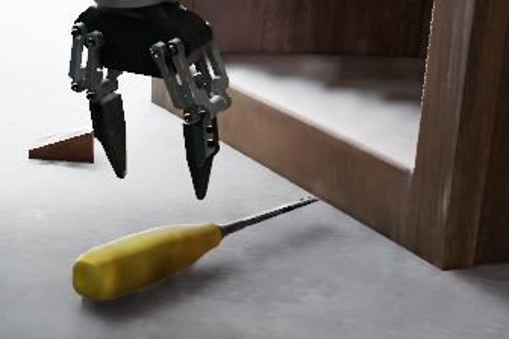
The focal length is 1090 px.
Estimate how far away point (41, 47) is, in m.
1.72
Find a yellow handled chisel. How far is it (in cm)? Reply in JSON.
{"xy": [182, 248], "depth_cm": 75.4}
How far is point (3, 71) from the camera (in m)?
1.49
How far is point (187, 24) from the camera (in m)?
0.66
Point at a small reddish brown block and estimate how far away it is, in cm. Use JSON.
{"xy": [62, 143], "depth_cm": 104.3}
